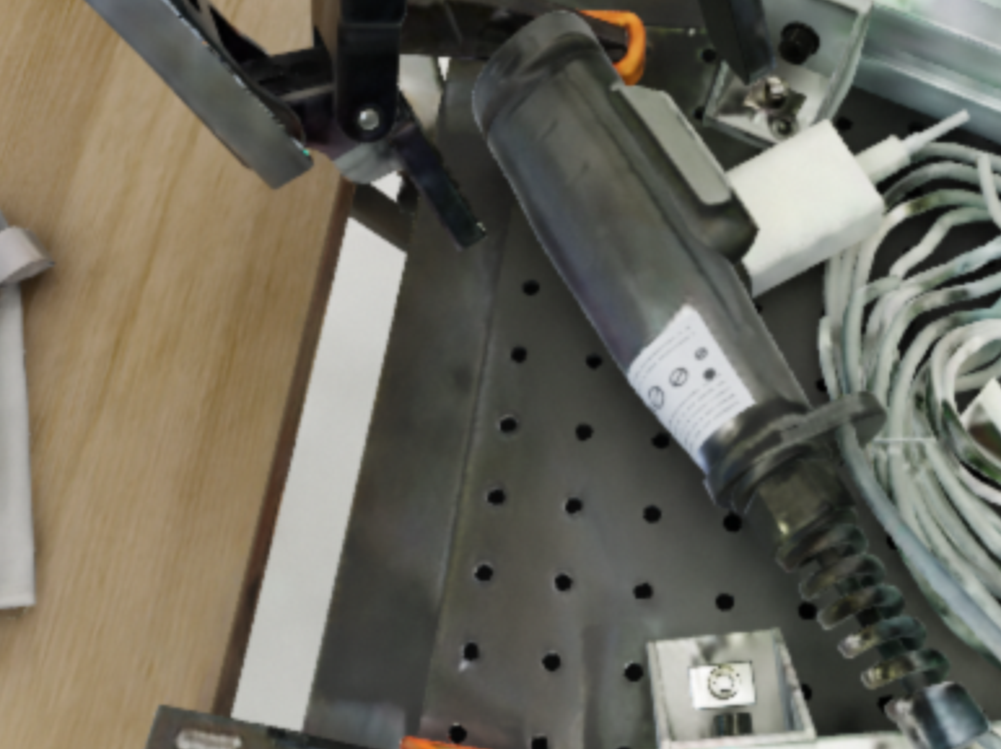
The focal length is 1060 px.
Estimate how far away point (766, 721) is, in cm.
30.6
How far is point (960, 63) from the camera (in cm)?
34.4
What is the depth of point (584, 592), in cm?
32.9
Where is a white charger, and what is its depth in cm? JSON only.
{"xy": [781, 193], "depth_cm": 34.1}
